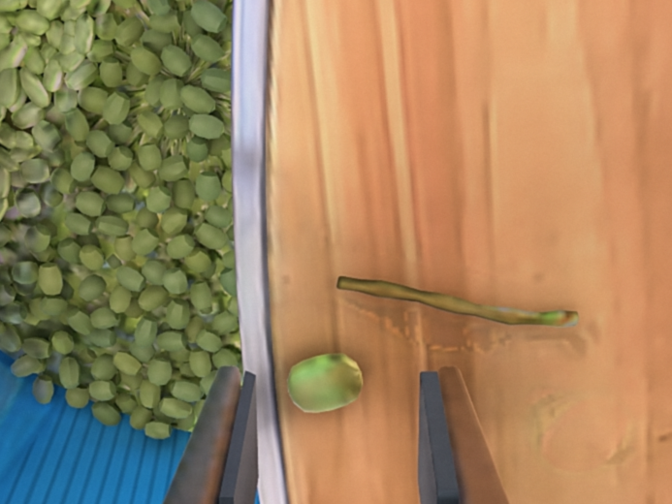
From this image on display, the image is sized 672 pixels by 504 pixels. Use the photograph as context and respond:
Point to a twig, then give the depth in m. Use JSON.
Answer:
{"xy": [348, 284], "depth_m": 0.209}

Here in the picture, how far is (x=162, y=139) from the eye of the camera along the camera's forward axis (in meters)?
0.50

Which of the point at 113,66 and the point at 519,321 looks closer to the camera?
the point at 519,321

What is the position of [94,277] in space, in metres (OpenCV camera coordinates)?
(-0.107, 0.011, 0.527)

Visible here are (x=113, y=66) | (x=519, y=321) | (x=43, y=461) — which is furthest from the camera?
(x=43, y=461)

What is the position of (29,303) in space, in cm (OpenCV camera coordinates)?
(-13.8, 2.3, 53.3)

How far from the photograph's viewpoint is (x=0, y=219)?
20.05 inches

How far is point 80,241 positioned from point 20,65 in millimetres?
80

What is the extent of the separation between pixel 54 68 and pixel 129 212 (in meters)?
0.07

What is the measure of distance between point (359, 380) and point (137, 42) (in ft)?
1.02

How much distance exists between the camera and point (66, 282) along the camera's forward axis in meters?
0.53

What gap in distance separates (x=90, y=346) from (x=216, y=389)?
1.188 feet

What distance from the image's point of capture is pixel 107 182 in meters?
0.50

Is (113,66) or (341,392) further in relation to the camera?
(113,66)

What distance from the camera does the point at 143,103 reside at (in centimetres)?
49.9

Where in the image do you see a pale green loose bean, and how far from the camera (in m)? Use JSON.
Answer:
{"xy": [339, 375], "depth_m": 0.211}

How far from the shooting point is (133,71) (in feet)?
1.61

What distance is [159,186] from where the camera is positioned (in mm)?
499

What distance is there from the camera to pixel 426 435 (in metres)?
0.19
